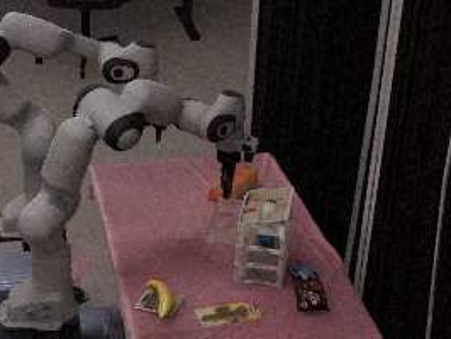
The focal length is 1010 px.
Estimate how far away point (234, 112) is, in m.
2.98
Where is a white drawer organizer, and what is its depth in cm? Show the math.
Position in the image: (260, 268)
Edge pixels: (243, 282), (252, 189)
Span in the image = sqrt((252 - 243)^2 + (282 - 189)^2) = 93 px
Physical span: about 30.4 cm
Distance from the camera = focal length * physical span / span in the image = 1010 * 30.4 / 93 = 330.2 cm
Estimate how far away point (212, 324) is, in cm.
294.3
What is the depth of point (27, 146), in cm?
308.7
